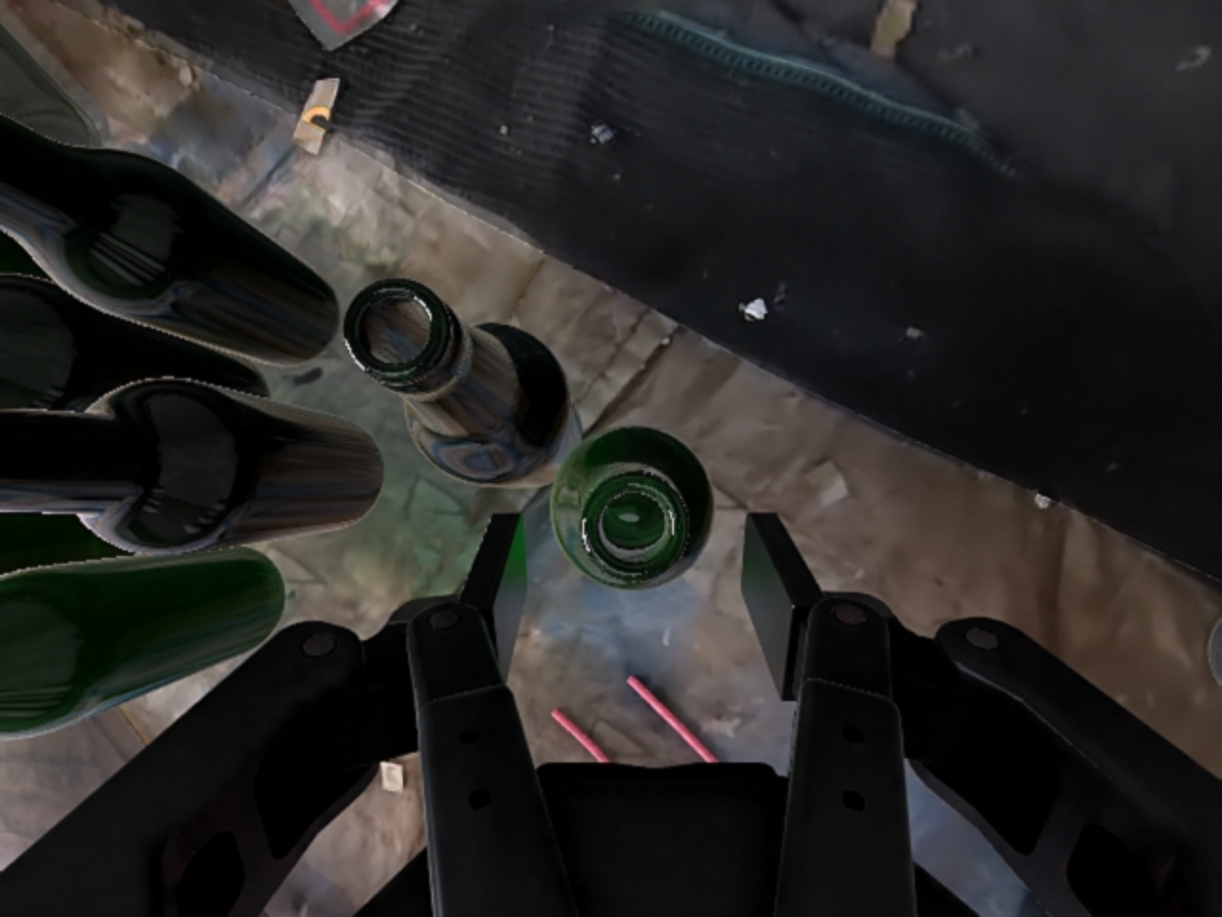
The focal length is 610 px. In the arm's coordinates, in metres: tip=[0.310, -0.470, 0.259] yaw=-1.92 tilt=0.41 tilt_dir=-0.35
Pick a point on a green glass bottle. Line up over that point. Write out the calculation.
Green glass bottle: at (617, 516)
Where the gripper would land: (619, 501)
Gap right in the image ≈ -0.001 m
Gap up in the image ≈ -0.010 m
Image right, in the arm's axes = (cos(yaw), sin(yaw)) = (cos(-1.92), sin(-1.92)) = (-0.342, -0.940)
Image up, in the arm's axes = (-sin(yaw), cos(yaw)) = (0.940, -0.342)
Move = gap right · image right + gap up · image up = -0.001 · (-0.342, -0.940) + (-0.010) · (0.940, -0.342) = (-0.009, 0.004) m
New position = tip + move = (0.310, -0.470) + (-0.009, 0.004) = (0.301, -0.466) m
Length of the move = √((-0.009)² + 0.004²) = 0.010 m
Already lined up (within 0.02 m)? 0.010 < 0.02, so yes
